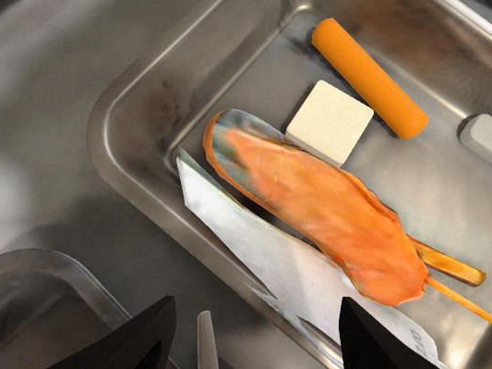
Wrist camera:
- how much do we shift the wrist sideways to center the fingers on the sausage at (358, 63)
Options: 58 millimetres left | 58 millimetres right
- 58 millimetres right
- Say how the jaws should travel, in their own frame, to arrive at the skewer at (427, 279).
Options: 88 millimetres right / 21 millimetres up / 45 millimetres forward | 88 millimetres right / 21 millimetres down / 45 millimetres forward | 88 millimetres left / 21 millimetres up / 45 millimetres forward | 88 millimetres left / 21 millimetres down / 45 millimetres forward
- 88 millimetres right / 21 millimetres down / 45 millimetres forward
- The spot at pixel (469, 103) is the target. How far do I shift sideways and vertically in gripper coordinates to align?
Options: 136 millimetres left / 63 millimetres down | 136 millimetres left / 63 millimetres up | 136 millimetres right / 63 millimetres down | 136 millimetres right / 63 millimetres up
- 136 millimetres right / 63 millimetres up
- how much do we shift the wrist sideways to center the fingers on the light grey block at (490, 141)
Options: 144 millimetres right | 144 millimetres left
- 144 millimetres right
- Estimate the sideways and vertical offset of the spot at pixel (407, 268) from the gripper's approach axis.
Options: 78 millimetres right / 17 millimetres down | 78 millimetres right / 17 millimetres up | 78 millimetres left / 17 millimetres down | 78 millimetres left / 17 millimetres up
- 78 millimetres right / 17 millimetres down
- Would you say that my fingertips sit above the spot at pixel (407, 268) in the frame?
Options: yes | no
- no
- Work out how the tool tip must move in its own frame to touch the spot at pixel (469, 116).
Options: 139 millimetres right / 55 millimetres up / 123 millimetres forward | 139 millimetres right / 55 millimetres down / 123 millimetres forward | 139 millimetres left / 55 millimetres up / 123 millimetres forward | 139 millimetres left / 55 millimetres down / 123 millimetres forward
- 139 millimetres right / 55 millimetres up / 123 millimetres forward
